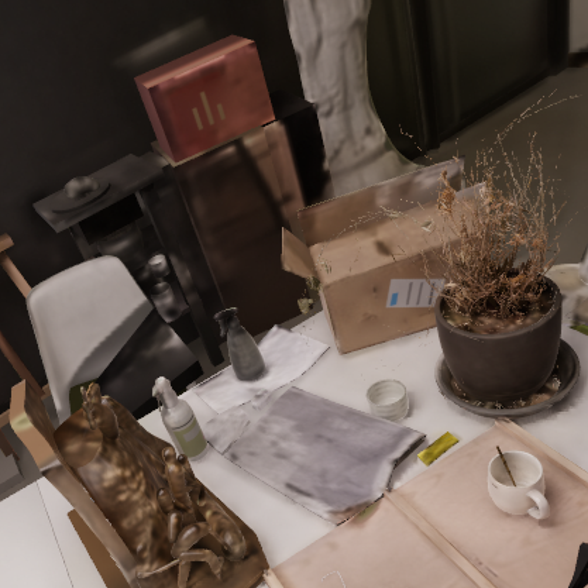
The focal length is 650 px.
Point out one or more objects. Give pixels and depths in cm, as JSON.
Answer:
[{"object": "brown sculpture", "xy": [176, 526], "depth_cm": 109.1}, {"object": "plant pot", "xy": [492, 347], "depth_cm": 123.9}]

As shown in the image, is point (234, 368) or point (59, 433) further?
point (234, 368)

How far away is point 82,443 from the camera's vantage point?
1179 mm

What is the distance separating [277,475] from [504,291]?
57.2cm

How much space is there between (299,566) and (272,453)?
0.287m

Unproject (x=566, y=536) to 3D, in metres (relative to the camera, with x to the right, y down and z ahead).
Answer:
(0.443, 0.401, 1.077)

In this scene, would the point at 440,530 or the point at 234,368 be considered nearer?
the point at 440,530

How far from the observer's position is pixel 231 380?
5.338 feet

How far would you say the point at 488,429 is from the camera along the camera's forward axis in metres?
1.304

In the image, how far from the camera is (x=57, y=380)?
2.237 metres

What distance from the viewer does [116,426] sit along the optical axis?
3.897ft

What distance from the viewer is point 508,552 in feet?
3.523

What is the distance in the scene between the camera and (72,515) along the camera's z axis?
1.330 meters

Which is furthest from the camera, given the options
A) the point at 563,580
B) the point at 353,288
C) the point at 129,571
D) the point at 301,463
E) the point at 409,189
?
the point at 409,189

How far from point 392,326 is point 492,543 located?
2.006 feet

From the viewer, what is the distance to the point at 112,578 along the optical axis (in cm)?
116.7

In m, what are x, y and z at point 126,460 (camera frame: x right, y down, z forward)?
(-0.317, 0.314, 1.166)

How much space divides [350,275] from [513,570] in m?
0.703
